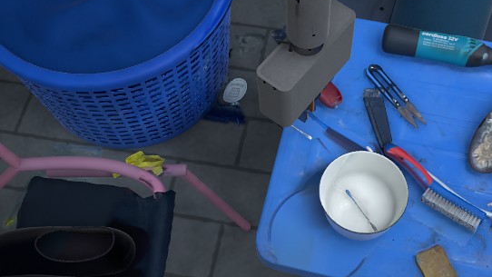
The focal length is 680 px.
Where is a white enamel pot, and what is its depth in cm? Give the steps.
Position in the image: (363, 182)
Edge pixels: (330, 162), (393, 225)
Apparent span = sqrt((393 - 330)**2 + (225 - 162)**2) = 89 px
Physical span ~ 11.2 cm
Distance = focal length * physical span / apparent span = 680 * 11.2 / 89 = 85.6 cm
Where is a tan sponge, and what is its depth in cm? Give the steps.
Position in the image: (437, 273)
Edge pixels: (422, 274), (450, 262)
Apparent span = sqrt((450 - 422)**2 + (274 - 262)**2) = 30 px
Physical span ~ 4.0 cm
Distance = focal length * physical span / apparent span = 680 * 4.0 / 30 = 90.7 cm
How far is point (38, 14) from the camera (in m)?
1.313
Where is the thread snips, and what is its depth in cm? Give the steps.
Position in the image: (413, 111)
Edge pixels: (368, 65), (413, 118)
Apparent span = sqrt((413 - 368)**2 + (118 - 65)**2) = 70 px
Physical span ~ 10.6 cm
Distance = focal length * physical span / apparent span = 680 * 10.6 / 70 = 103.0 cm
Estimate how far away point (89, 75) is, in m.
1.221
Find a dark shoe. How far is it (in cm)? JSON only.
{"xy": [95, 260], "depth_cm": 99.2}
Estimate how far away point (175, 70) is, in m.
1.289
